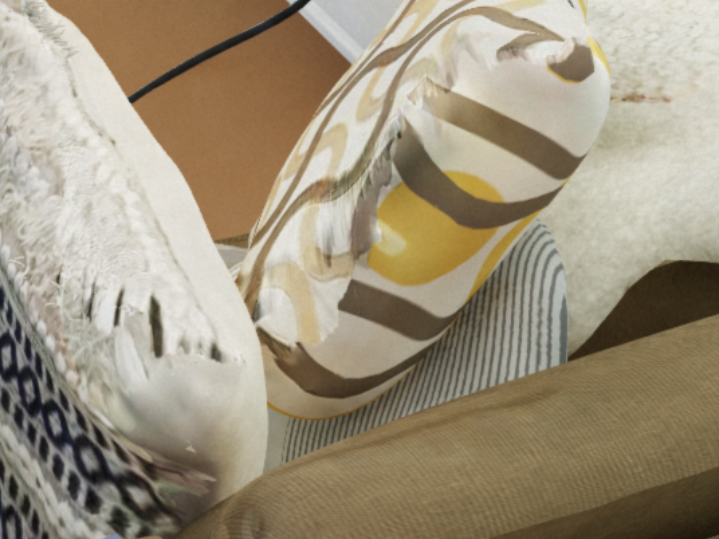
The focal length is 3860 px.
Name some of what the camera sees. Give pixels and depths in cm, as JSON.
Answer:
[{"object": "white patterned cushion", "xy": [381, 168], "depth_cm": 284.2}, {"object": "cream fringed cushion", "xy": [116, 349], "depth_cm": 275.6}]

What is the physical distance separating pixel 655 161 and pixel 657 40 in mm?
144

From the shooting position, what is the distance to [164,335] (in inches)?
107.80

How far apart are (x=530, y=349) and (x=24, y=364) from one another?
0.380 meters

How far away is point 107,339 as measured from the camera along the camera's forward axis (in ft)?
9.070

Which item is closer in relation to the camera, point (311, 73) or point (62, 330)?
point (62, 330)

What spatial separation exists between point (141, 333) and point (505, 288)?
1.067 ft

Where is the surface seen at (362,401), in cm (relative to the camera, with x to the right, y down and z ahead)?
(0.3, 10.0, 293.3)

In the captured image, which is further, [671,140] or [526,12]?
[671,140]

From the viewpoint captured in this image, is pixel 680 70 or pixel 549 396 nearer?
pixel 549 396

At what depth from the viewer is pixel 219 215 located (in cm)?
431.9

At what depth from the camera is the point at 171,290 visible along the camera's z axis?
2771 millimetres

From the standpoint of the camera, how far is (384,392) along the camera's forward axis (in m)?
2.957

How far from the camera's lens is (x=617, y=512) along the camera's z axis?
2.638 m

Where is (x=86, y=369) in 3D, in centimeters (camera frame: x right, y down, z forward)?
(-19.6, 7.2, 277.7)

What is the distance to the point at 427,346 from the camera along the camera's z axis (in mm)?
2931

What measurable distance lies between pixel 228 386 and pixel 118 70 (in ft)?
6.098

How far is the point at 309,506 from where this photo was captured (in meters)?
2.564
